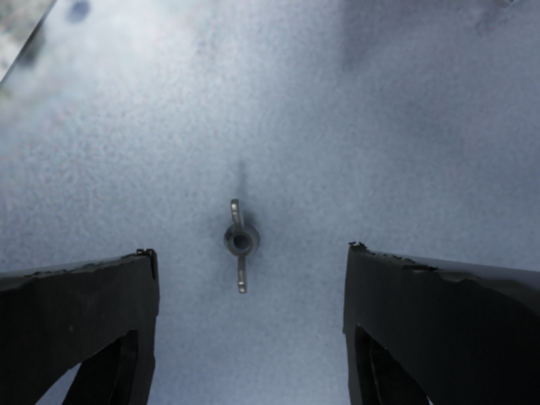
depth from camera for the spot at pixel (143, 70)
Report lengths in cm. Leave out the unit.
12.0

Quick sanity check: is the spot at pixel (259, 228) closer than 3.4 centimetres to the end effector tips? True or false?
false

How far are the gripper fingertips from the spot at pixel (315, 36) in cm? Leave out the unit.
7.0

Measure the sideways offset of the spot at pixel (143, 70) from the jaws. Report lengths in cm. Leave out the unit. Count right as positive.
-2.9

up or down in the cam view to aim at the spot at pixel (143, 70)
up

